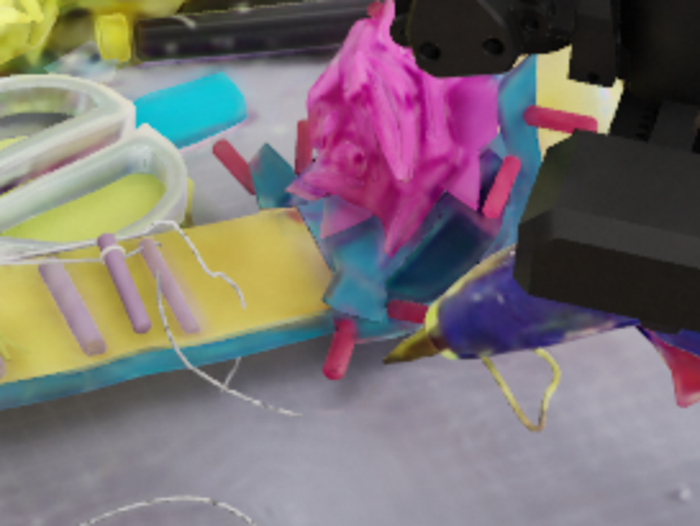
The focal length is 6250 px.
**dist the surface at (516, 293) to the surface at (50, 114)?
1: 0.97m
2: 0.25m
3: 0.49m**
2

**I'd like the distance from the camera to the white handled scissors near (83, 162).
1: 0.98m
2: 3.75m
3: 1.92m
4: 7.33m**
3

**distance from camera to the black utility knife near (229, 32)?
1: 1.98m
2: 3.25m**
1

**In the actual world, the black utility knife near (229, 32) is how far from the white handled scissors near (83, 162)?
1: 0.08m
2: 0.24m
3: 0.14m**
1

**From the camera, how far is the surface at (516, 293)?
1: 1.76m
2: 2.52m
3: 3.60m**
1

**Give me the range from the camera to the surface at (293, 499).
1: 4.83m
2: 2.97m
3: 1.82m**
3

**What distance is the surface at (170, 52) from the camera at?
1: 3.61m
2: 1.08m
3: 0.59m
4: 1.98m**
4

**Give the 3D distance separating the surface at (252, 311) and the surface at (278, 52).
1: 0.15m
2: 0.31m**
1

